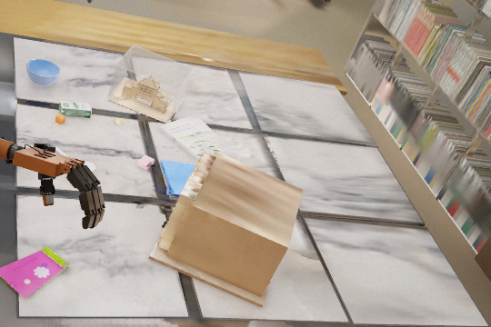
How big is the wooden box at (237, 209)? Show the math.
Physical span ≈ 45.4 cm
Edge pixels: (205, 283), (255, 168)
Span in pixels = sqrt((255 - 205)^2 + (283 - 168)^2) = 125 px
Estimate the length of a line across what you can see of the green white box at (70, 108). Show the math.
Physical span ≈ 13.6 cm
Edge pixels: (59, 107), (91, 111)
Span in pixels = sqrt((91 - 59)^2 + (111 - 107)^2) = 32 px
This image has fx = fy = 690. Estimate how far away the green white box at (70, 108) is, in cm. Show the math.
Depth = focal length * physical span / span in pixels = 690 * 13.6 / 32 = 293.2 cm
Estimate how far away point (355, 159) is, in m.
3.319
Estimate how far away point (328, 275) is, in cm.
256.3
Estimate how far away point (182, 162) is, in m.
2.869
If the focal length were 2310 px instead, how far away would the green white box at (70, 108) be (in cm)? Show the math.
Depth = focal length * physical span / span in pixels = 2310 * 13.6 / 32 = 981.8 cm
